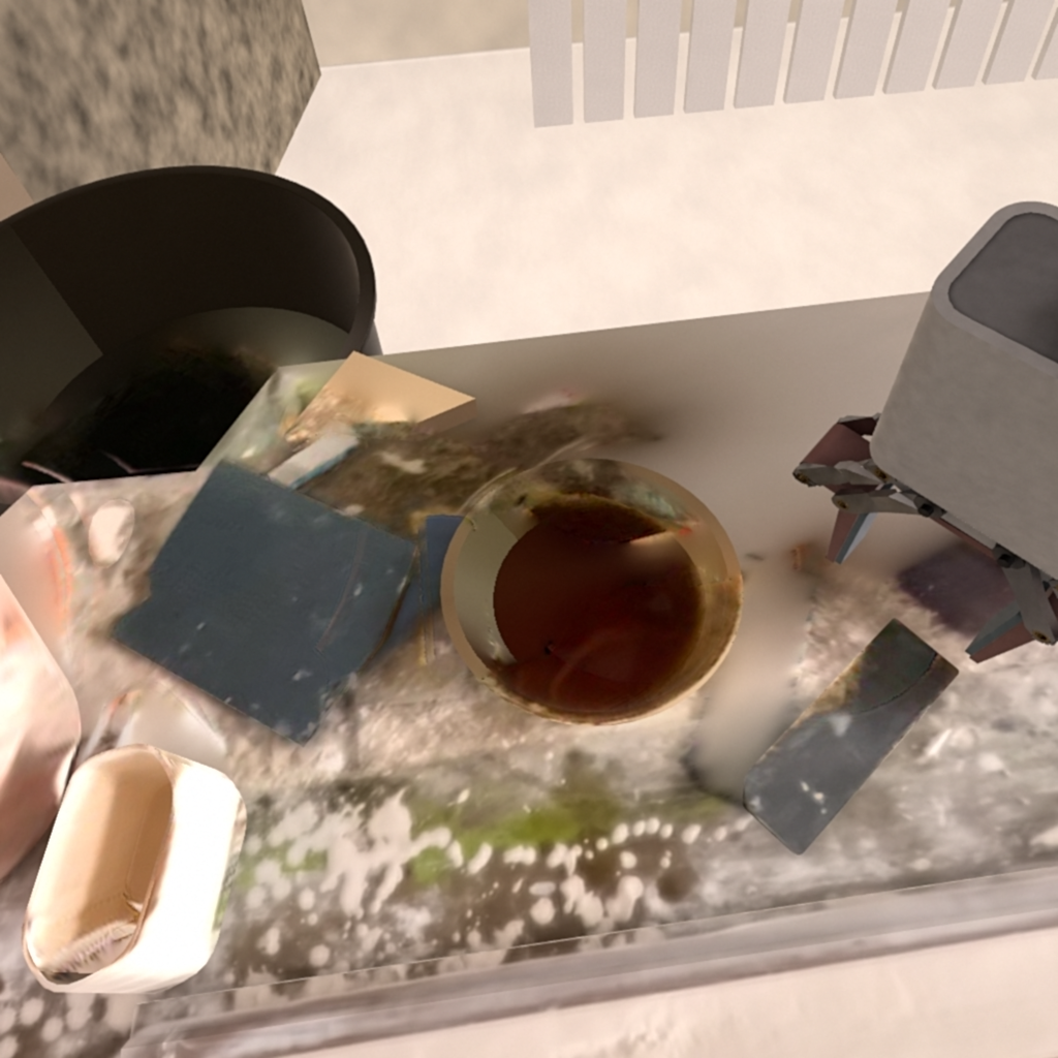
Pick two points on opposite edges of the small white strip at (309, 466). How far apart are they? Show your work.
Actual span ≈ 6.1 cm
Edge pixels: (283, 484), (355, 436)
Span in the image = √((355 - 283)² + (484 - 436)²) = 87 px
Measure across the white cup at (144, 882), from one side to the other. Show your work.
Actual span ≈ 9.4 cm
Edge pixels: (46, 850), (225, 909)
Span in the image = √((225 - 46)² + (909 - 850)²) = 188 px
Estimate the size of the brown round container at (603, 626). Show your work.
Actual span ≈ 17.4 cm
Edge pixels: (440, 592), (742, 592)
Span in the image = 742 - 440 = 302 px
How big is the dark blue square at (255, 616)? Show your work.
Actual span ≈ 14.5 cm
Edge pixels: (211, 695), (321, 502)
Span in the image = √((321 - 211)² + (695 - 502)²) = 222 px
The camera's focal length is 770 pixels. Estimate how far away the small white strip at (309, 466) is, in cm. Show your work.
Depth = focal length × actual span / span in the image = 770 × 6.1 / 87 = 54.0 cm
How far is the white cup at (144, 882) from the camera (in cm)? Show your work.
Depth = focal length × actual span / span in the image = 770 × 9.4 / 188 = 38.5 cm
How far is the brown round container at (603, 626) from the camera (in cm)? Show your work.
Depth = focal length × actual span / span in the image = 770 × 17.4 / 302 = 44.4 cm
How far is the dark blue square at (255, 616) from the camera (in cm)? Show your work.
Depth = focal length × actual span / span in the image = 770 × 14.5 / 222 = 50.3 cm
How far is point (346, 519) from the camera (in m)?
0.53
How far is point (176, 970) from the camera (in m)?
0.37
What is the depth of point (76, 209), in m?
0.90
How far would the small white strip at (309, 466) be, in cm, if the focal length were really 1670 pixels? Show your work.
Depth = focal length × actual span / span in the image = 1670 × 6.1 / 87 = 117.1 cm
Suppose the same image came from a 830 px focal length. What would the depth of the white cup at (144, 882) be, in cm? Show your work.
Depth = focal length × actual span / span in the image = 830 × 9.4 / 188 = 41.5 cm
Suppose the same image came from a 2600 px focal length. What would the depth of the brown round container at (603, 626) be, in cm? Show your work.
Depth = focal length × actual span / span in the image = 2600 × 17.4 / 302 = 149.8 cm
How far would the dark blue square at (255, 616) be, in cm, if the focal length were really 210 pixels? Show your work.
Depth = focal length × actual span / span in the image = 210 × 14.5 / 222 = 13.7 cm
